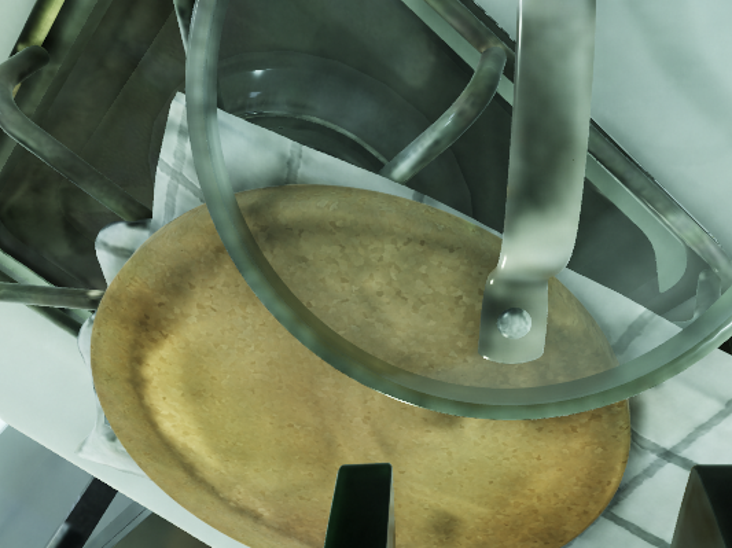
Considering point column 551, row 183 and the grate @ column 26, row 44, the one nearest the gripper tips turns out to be point column 551, row 183.
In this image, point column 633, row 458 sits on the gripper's right.
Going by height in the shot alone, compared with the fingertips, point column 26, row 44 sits higher.
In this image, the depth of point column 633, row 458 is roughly 25 centimetres.
